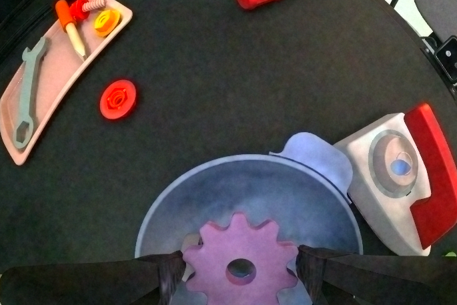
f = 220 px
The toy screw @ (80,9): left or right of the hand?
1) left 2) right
1
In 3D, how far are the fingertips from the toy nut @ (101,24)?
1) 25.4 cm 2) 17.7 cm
1
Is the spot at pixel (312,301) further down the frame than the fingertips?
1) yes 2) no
1
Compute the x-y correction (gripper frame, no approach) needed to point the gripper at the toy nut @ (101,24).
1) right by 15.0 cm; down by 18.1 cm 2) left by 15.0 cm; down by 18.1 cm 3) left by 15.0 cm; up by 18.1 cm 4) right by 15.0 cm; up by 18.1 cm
3
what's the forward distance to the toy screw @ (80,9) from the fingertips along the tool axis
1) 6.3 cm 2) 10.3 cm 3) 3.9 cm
2
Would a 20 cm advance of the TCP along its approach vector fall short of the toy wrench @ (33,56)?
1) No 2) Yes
1
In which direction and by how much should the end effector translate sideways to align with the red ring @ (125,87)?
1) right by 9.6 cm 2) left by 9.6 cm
2
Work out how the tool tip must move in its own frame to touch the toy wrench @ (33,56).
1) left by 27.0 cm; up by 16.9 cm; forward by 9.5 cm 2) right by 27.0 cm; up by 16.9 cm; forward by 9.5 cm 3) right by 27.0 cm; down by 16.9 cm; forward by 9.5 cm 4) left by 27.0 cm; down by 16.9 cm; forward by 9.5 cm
1
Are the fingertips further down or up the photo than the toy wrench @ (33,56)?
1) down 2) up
1
